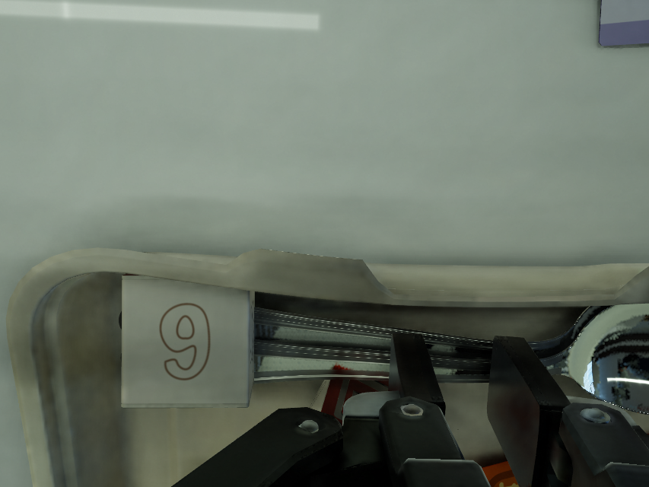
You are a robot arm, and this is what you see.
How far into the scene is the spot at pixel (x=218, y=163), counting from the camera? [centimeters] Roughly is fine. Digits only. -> 18
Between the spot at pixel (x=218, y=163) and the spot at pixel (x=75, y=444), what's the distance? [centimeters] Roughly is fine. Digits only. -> 8
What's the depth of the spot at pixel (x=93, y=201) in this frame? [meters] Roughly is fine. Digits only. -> 0.18
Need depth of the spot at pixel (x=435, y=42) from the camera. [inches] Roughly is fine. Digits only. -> 6
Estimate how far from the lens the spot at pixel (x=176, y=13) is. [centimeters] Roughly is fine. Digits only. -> 16
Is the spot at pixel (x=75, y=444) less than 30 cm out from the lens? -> yep
